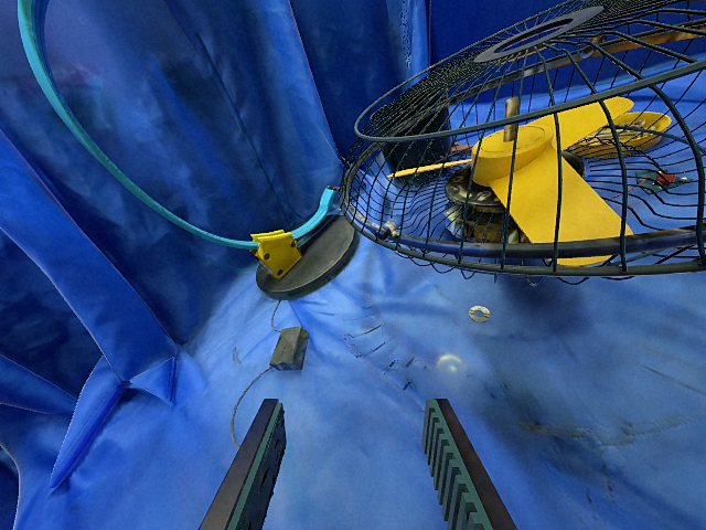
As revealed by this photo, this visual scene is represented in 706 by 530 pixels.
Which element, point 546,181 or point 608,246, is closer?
point 608,246

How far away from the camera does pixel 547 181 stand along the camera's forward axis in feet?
0.461

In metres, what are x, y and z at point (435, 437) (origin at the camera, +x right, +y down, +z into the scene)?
(0.030, 0.063, 0.078)

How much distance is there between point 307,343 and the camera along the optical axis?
220mm

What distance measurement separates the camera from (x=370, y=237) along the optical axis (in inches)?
4.86

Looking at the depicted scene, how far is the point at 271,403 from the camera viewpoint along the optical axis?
86mm

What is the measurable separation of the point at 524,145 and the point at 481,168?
0.094 feet

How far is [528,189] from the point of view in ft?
0.482

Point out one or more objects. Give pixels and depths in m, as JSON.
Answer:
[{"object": "small rectangular box", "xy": [282, 353], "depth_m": 0.202}]

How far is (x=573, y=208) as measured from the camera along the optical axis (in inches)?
4.80

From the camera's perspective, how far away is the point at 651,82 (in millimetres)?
55

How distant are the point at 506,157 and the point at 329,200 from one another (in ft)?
0.773

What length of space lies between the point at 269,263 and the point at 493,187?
26.1 centimetres

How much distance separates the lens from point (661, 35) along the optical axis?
0.540 feet

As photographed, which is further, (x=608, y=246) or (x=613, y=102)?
(x=613, y=102)

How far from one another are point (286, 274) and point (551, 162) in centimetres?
28.7

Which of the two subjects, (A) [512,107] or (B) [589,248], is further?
(A) [512,107]

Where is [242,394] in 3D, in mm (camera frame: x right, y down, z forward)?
(-107, 125, 207)
